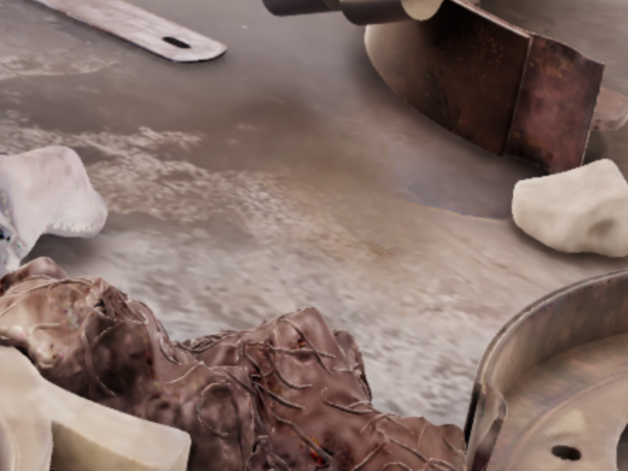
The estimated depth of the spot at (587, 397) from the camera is 59 cm.
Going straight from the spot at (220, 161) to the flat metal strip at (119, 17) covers 11 cm.
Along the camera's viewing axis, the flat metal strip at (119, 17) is 83 cm out.
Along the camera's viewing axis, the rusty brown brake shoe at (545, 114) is 77 cm out.
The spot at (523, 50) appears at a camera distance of 77 cm.
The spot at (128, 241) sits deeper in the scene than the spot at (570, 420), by 10 cm.
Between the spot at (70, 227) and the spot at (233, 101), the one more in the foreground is the spot at (70, 227).
